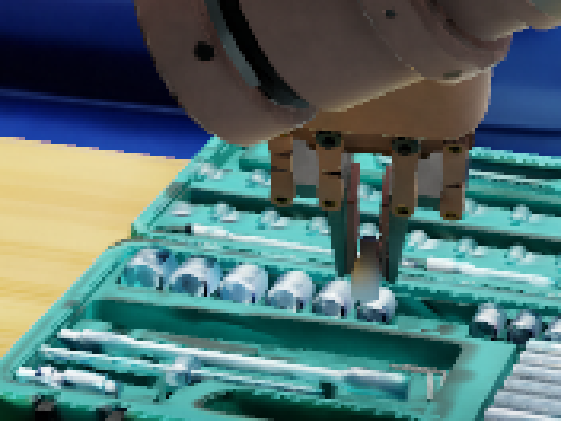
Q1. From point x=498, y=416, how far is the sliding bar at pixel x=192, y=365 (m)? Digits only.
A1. 0.12

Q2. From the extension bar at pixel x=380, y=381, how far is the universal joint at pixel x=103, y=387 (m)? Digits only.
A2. 0.11

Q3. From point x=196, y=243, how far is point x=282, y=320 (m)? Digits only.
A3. 0.08

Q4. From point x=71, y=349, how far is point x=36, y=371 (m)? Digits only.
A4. 0.06

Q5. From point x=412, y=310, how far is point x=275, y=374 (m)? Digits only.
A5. 0.12

